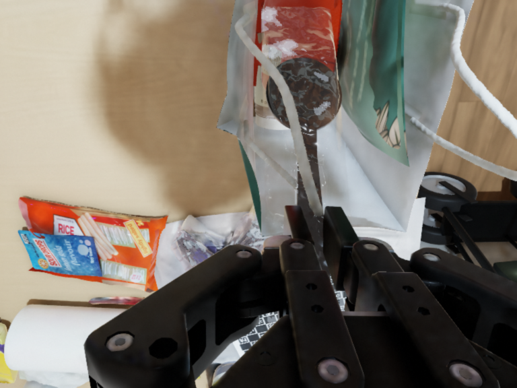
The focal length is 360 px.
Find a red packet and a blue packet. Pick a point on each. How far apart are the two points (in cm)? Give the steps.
Red packet: pixel (117, 251), depth ≈ 55.9 cm
Blue packet: pixel (71, 248), depth ≈ 55.9 cm
Gap across the image ≈ 7.2 cm
Depth gap = 55.9 − 55.9 = 0.0 cm
Total distance = √(gap across the image² + depth gap²) = √(7.2² + 0.0²) = 7.2 cm
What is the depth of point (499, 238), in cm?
127.4
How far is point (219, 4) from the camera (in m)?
0.427
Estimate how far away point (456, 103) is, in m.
1.270
